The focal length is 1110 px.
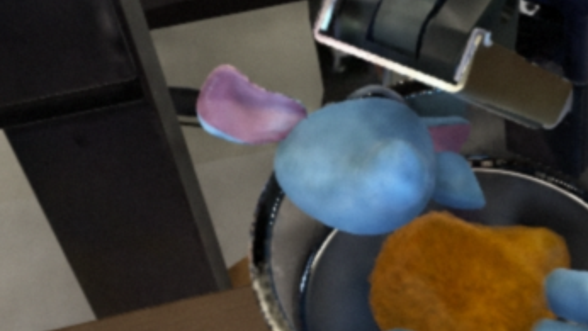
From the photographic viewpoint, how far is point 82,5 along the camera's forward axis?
473mm

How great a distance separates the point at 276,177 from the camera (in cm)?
26.9

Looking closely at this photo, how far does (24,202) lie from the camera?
1.333m

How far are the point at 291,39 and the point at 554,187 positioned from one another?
1.166 metres

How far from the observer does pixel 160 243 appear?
1.986ft

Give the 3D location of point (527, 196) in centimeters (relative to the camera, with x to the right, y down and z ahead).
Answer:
(6.2, 0.8, 29.7)

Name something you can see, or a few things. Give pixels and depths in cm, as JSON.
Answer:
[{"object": "plush elephant toy", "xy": [432, 277], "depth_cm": 24.8}]

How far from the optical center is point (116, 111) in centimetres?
52.8

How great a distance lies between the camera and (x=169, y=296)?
0.641 metres

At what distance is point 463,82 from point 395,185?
49 millimetres

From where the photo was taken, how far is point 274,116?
27.0 centimetres

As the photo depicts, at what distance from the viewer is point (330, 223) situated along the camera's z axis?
258 mm

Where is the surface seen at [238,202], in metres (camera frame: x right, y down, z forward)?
(-0.064, 0.043, 1.282)
